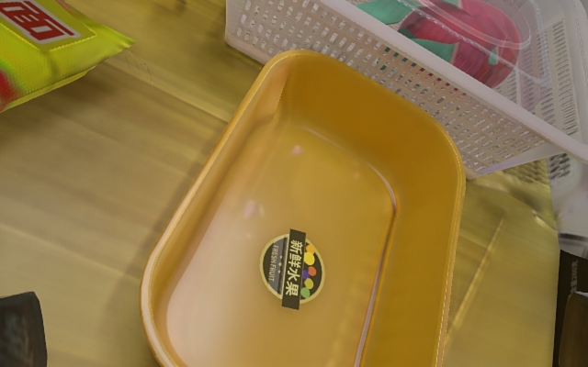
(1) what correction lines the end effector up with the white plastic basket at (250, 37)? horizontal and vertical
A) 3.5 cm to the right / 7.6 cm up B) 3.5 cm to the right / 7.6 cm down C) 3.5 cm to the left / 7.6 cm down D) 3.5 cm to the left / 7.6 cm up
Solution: D
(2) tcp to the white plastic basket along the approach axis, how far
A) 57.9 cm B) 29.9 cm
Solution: B
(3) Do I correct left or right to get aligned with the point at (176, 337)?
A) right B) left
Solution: B
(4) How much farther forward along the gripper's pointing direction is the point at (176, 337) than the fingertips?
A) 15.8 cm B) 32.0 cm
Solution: A
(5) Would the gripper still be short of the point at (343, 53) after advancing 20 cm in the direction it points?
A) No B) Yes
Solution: B
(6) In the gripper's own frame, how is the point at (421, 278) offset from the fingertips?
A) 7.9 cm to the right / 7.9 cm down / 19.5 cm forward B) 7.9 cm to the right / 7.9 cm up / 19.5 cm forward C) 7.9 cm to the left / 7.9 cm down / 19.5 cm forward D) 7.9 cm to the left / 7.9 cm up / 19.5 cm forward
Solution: A
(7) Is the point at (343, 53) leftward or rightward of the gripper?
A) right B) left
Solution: A
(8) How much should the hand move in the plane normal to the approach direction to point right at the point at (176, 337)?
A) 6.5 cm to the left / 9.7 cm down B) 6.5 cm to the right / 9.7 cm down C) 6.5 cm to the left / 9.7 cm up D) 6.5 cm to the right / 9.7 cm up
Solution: A
